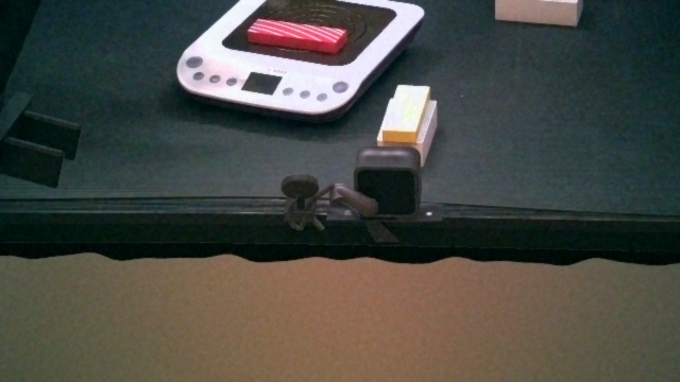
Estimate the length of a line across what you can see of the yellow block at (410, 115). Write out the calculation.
Real span ~ 2.7 cm
Opposite edges: (390, 108), (422, 119)
Span in the image = sqrt((422 - 390)**2 + (119 - 108)**2) = 34 px
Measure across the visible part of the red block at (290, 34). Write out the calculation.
Real span ~ 7.9 cm
Opposite edges: (248, 29), (346, 42)
Span in the image = sqrt((346 - 248)**2 + (42 - 29)**2) = 99 px
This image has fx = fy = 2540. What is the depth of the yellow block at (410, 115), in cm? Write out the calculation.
Distance = focal length * real span / span in the image = 2540 * 2.7 / 34 = 201.7 cm
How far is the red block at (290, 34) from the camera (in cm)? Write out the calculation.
Distance = focal length * real span / span in the image = 2540 * 7.9 / 99 = 202.7 cm
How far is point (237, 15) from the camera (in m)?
2.07
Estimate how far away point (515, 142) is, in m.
1.93
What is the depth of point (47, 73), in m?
2.06
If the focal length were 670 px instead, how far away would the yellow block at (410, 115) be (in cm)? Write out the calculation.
Distance = focal length * real span / span in the image = 670 * 2.7 / 34 = 53.2 cm
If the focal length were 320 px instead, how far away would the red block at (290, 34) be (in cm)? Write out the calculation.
Distance = focal length * real span / span in the image = 320 * 7.9 / 99 = 25.5 cm
